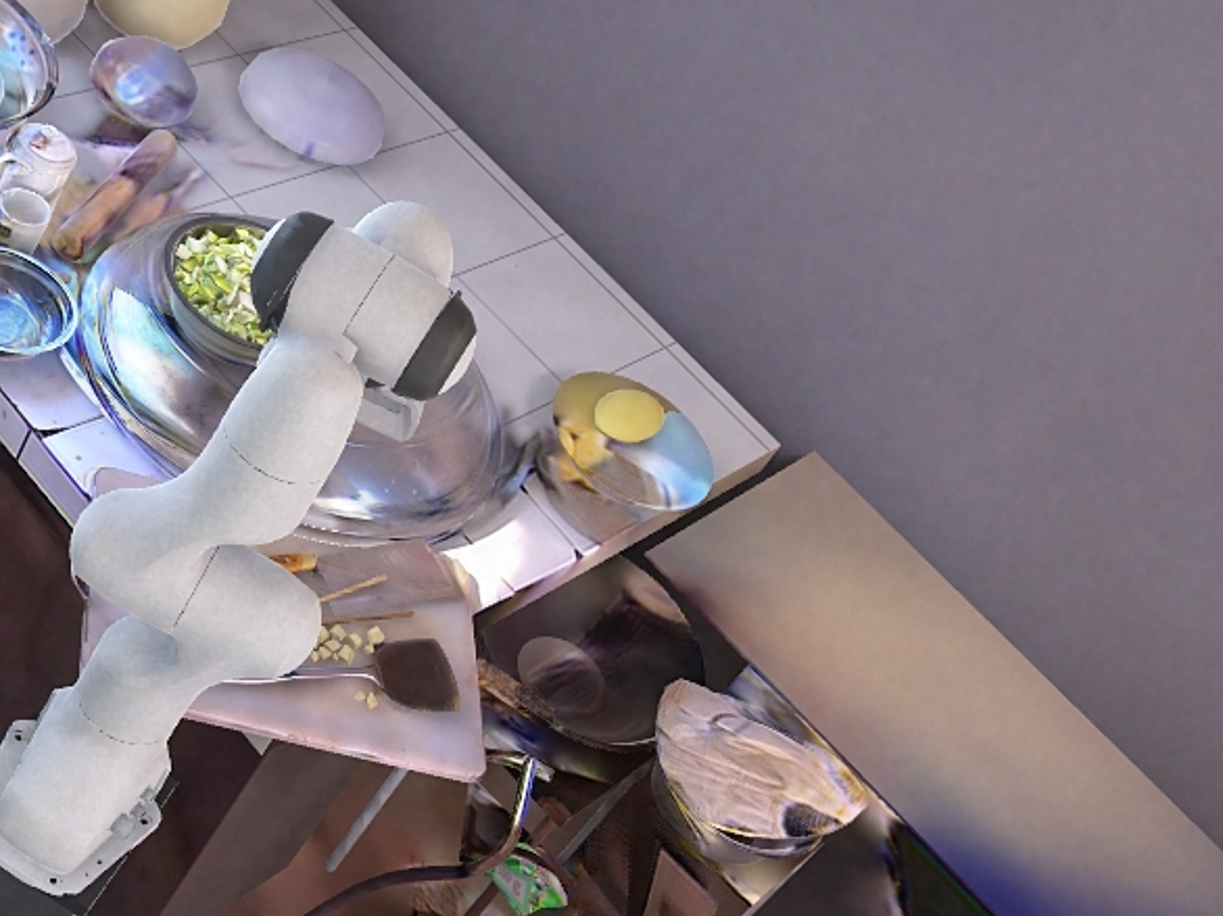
The span of the cloth near <754, 789> along its longest direction is 0.28 metres.
Measured point to point, the cloth near <754, 789> and the cutting board near <278, 716> are 0.68 metres apart.
